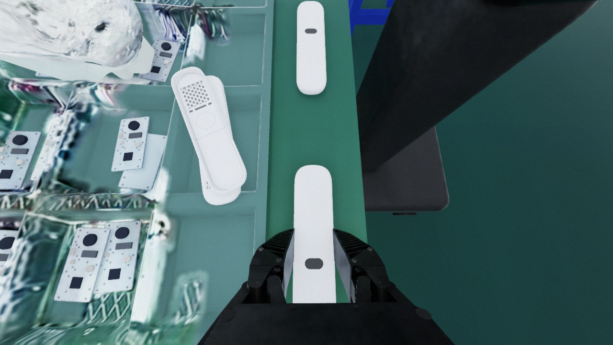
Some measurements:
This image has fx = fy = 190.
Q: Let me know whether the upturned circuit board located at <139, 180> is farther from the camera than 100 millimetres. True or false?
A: true
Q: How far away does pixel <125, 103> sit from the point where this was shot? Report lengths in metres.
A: ~0.223 metres
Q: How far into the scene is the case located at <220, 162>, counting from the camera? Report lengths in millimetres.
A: ~187 millimetres
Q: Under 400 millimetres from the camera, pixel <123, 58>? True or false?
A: true
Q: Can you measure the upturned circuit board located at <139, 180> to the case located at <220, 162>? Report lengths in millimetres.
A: ~102 millimetres
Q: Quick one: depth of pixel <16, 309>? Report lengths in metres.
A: ~0.158 metres
